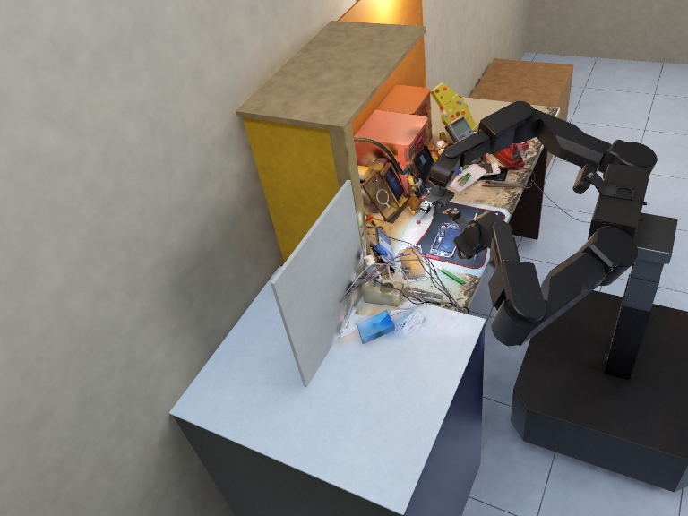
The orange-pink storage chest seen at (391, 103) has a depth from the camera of 2.26 meters.
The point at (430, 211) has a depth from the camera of 2.11 meters.
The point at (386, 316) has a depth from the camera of 1.65 meters.
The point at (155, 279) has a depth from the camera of 1.39 meters.
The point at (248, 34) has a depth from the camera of 1.50 meters.
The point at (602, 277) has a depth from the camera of 1.51 meters.
